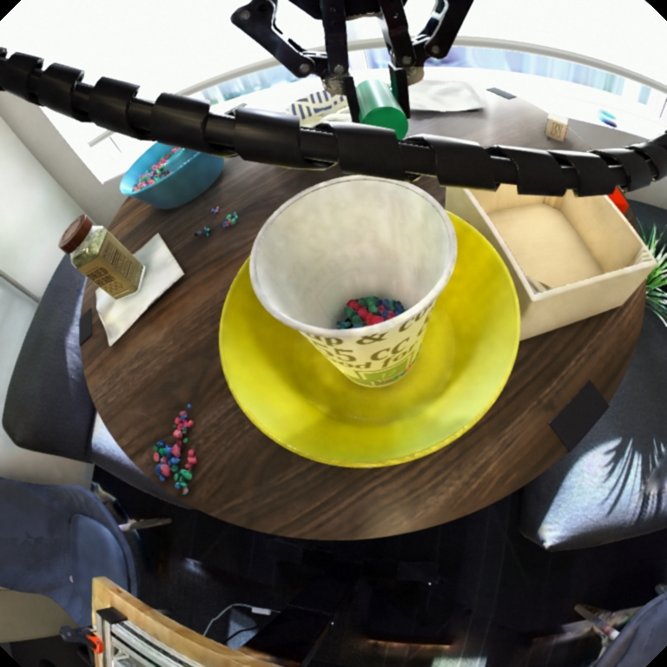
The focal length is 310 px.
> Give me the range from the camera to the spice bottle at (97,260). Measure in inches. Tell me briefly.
I'd estimate 10.0 inches.
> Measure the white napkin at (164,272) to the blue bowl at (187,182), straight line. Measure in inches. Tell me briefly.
I get 4.8 inches.
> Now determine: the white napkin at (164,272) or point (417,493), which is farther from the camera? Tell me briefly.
It's the white napkin at (164,272).
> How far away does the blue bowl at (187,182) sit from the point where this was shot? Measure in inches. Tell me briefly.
It's about 13.3 inches away.
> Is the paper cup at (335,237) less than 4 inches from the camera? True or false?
False.
